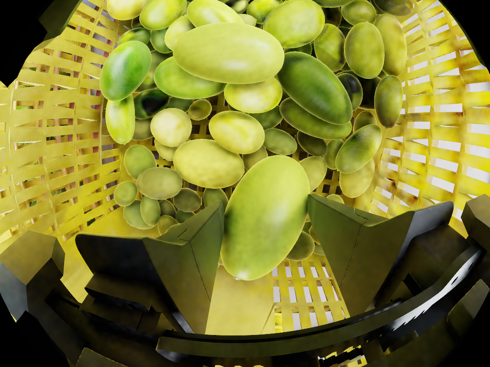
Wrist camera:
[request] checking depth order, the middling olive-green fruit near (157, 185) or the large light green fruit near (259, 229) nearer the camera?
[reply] large light green fruit
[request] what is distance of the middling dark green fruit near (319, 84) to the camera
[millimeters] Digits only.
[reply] 109
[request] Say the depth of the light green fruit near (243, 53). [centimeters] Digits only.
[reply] 8.6
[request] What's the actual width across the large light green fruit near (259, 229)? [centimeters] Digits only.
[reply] 4.6
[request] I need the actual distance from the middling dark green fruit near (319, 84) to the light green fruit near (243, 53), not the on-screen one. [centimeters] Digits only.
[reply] 5.8
